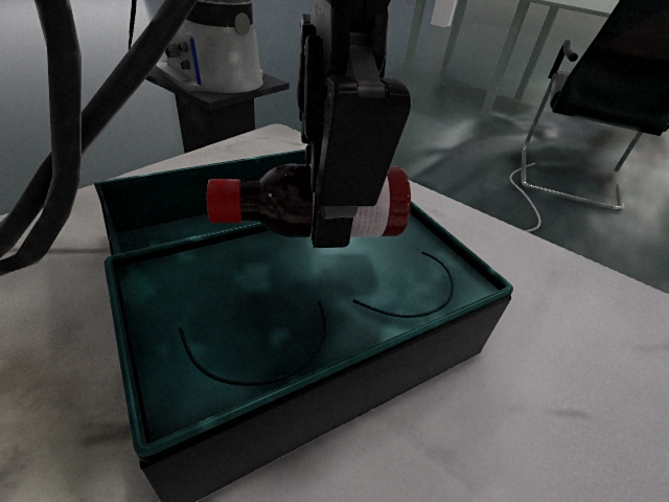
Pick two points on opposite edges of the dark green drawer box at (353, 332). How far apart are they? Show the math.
Actual size ≈ 23.6 cm
Opposite edges: (123, 385), (510, 296)
Size in pixels = sqrt((510 - 123)^2 + (385 - 296)^2) = 397 px
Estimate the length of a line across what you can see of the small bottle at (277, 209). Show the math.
Actual size ≈ 3.8 cm
Opposite edges: (277, 166), (277, 234)
Size in pixels = 234 - 166 = 68 px
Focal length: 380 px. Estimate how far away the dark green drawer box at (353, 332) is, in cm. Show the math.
Distance = focal length * actual size / size in pixels = 380 * 23.6 / 397 = 22.6 cm
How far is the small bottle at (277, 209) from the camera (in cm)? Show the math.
Distance = focal length * actual size / size in pixels = 380 * 3.8 / 68 = 21.2 cm
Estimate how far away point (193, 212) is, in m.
0.403
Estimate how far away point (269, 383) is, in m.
0.197
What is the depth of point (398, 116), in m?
0.130
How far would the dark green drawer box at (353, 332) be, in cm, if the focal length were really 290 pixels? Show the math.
Distance = focal length * actual size / size in pixels = 290 * 23.6 / 397 = 17.2 cm
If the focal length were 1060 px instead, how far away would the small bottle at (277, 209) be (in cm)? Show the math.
Distance = focal length * actual size / size in pixels = 1060 * 3.8 / 68 = 59.2 cm
